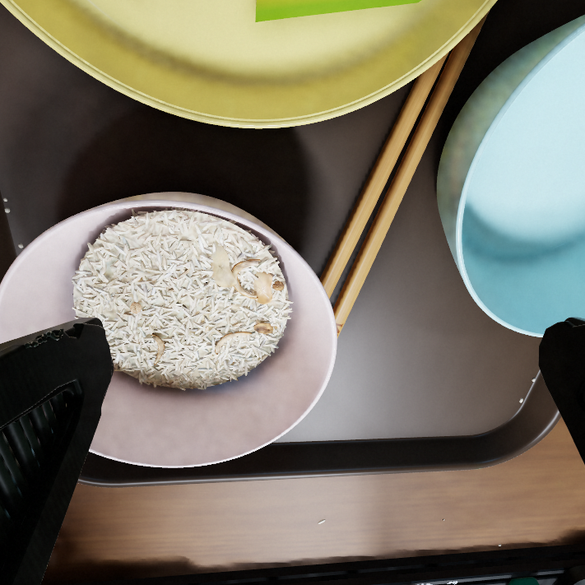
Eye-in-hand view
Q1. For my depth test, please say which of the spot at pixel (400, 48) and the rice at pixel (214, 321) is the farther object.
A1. rice at pixel (214, 321)

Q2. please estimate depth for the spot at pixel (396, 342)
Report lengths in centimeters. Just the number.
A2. 22.8

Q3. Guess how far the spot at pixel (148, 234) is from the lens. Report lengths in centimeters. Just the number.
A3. 16.5

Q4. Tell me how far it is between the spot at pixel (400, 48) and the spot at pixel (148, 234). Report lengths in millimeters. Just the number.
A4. 111

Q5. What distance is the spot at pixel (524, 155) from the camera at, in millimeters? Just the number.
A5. 180

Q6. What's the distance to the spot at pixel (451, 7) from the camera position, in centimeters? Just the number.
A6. 14.1

